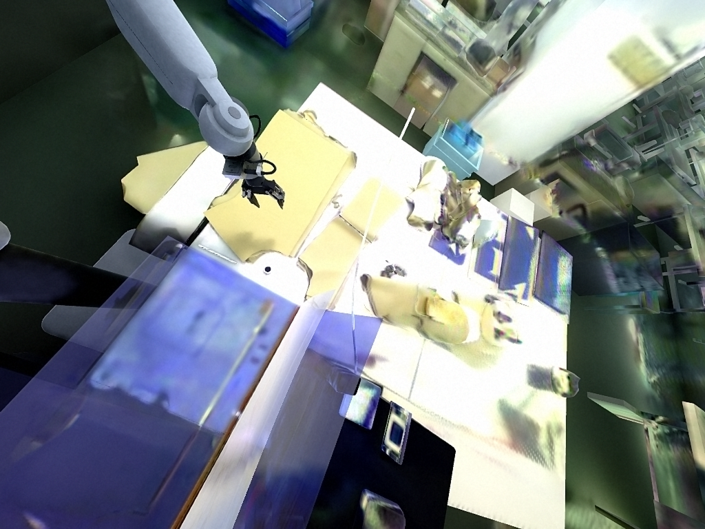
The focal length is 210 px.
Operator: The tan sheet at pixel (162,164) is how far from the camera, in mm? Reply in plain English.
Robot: From where the picture was taken, the tan sheet at pixel (162,164) is about 870 mm away.
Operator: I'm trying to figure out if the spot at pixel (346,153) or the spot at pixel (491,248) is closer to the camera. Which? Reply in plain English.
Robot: From the camera's viewpoint, the closer of the spot at pixel (346,153) and the spot at pixel (491,248) is the spot at pixel (346,153).
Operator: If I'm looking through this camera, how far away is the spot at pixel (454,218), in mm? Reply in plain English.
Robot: The image puts the spot at pixel (454,218) at a depth of 1093 mm.
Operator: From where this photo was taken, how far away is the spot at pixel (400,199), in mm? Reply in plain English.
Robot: The estimated depth of the spot at pixel (400,199) from the camera is 1090 mm.
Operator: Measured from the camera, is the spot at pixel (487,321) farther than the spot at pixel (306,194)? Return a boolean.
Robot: True
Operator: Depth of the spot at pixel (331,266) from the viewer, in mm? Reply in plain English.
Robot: Looking through the camera, the spot at pixel (331,266) is about 870 mm away.
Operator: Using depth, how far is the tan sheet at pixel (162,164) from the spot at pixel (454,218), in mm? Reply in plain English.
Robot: The direct distance between the tan sheet at pixel (162,164) and the spot at pixel (454,218) works out to 1350 mm.
